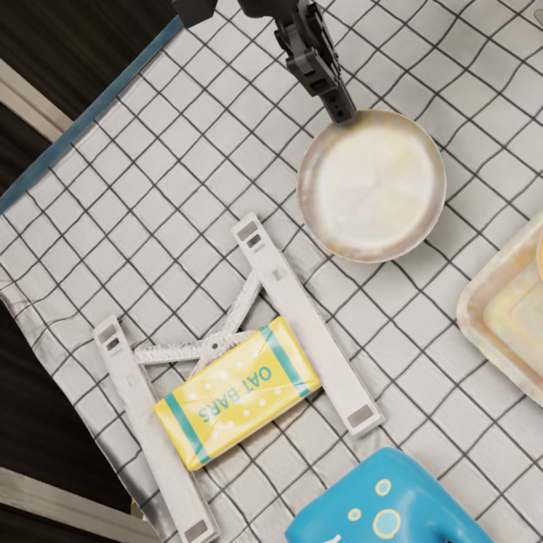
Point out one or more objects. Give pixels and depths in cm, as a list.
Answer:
- round plate (374, 190): 97.3 cm
- white folding stand (272, 261): 105.4 cm

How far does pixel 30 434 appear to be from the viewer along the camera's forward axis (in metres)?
1.446

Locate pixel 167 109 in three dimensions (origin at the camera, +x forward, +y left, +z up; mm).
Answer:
(1218, 118, 184)

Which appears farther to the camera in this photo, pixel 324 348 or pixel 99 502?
pixel 99 502

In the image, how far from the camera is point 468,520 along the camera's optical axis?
84.9 cm

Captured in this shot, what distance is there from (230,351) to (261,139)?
25.5cm

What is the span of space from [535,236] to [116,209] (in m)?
0.475

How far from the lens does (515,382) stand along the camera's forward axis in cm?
89.7

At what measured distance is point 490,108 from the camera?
1.036m

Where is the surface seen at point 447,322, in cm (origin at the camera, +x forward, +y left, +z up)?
(96.6, -15.9, -4.6)

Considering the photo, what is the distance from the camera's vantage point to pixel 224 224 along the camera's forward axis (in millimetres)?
1121

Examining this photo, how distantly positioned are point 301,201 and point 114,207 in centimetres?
29.0

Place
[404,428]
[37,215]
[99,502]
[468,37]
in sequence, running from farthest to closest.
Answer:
[99,502]
[37,215]
[468,37]
[404,428]

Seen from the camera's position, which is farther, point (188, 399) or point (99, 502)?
point (99, 502)

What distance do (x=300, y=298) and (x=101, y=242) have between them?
274mm

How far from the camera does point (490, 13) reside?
107.1 centimetres

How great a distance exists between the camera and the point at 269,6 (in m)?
0.887

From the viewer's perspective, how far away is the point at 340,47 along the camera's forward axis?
1143 mm
